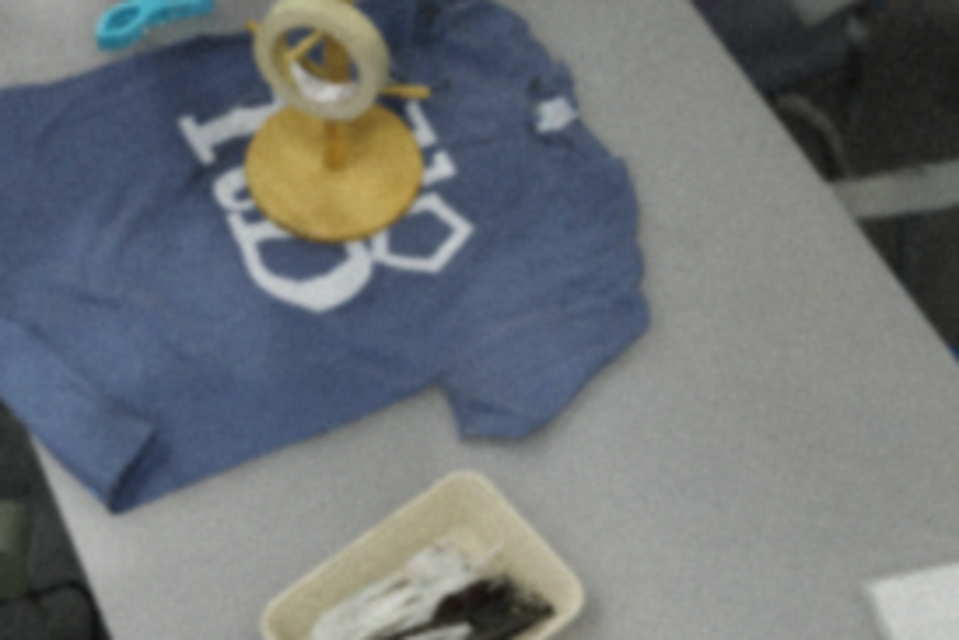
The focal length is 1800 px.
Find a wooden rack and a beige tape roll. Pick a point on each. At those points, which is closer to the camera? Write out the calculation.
Wooden rack: at (337, 159), depth ≈ 163.4 cm
Beige tape roll: at (362, 54), depth ≈ 144.8 cm
Compare the depths: 144.8 < 163.4
Closer to the camera: beige tape roll
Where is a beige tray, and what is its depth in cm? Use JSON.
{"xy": [432, 519], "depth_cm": 144.3}
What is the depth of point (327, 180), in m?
1.64
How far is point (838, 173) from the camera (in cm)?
236.0
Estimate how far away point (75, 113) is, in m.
1.70
